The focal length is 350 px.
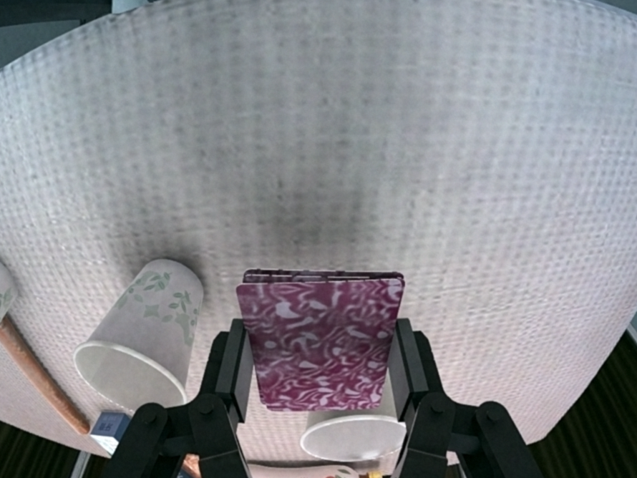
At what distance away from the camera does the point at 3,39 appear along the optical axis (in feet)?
2.032

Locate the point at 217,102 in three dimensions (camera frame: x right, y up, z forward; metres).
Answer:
(-0.054, 0.073, 0.170)

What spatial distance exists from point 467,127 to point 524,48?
6.0 centimetres

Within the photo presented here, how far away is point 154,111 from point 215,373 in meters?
0.143

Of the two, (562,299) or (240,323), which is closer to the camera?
(240,323)

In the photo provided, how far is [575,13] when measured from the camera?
0.436 ft

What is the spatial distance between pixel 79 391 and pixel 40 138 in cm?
33.7

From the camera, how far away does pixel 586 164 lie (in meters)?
0.185

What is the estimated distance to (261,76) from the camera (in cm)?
16.3

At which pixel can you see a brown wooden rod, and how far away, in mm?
[18,350], 278 mm

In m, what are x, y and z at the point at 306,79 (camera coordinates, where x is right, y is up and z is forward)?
(-0.006, 0.082, 0.164)

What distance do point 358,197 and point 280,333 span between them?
0.102 metres

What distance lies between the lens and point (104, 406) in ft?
1.179

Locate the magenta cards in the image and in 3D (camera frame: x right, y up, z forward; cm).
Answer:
(321, 366), at (0.1, -5.4, 14.0)

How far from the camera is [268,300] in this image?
0.119 metres

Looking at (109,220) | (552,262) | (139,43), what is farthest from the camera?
(552,262)

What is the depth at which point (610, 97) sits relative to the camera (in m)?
0.158

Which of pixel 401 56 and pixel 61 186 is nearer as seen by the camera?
pixel 401 56

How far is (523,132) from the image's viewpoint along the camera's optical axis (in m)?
0.177
